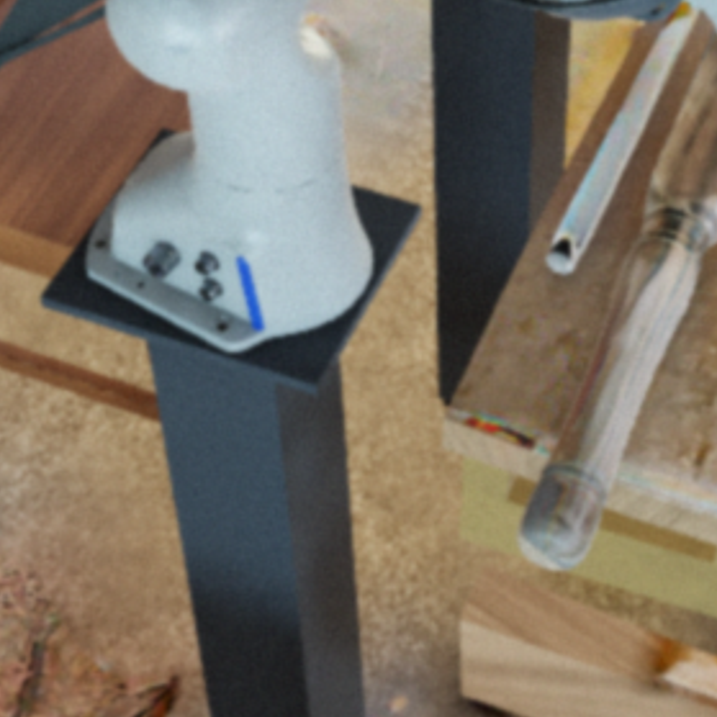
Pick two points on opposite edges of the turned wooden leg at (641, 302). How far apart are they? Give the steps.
True span ≈ 5.9 cm
Edge pixels: (614, 292), (680, 317)
Apparent span = √((680 − 614)² + (317 − 292)²) = 71 px
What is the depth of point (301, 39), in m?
1.528
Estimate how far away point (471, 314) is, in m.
2.527
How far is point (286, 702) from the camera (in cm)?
206.5
